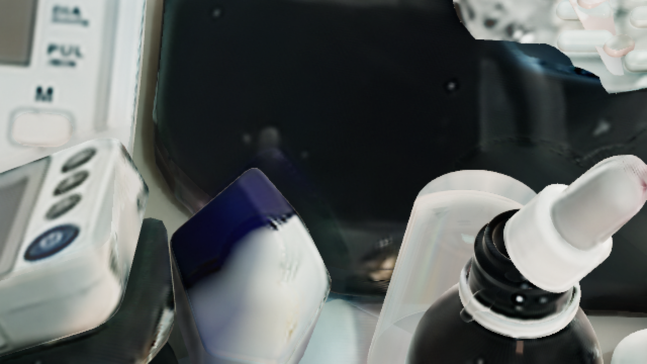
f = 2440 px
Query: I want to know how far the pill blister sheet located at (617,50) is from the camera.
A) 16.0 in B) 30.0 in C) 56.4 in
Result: B)
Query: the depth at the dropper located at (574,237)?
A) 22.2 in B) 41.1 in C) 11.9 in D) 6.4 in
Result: A)
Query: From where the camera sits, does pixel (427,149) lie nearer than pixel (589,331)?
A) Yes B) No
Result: B)
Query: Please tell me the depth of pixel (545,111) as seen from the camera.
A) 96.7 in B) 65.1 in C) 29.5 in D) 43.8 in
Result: C)
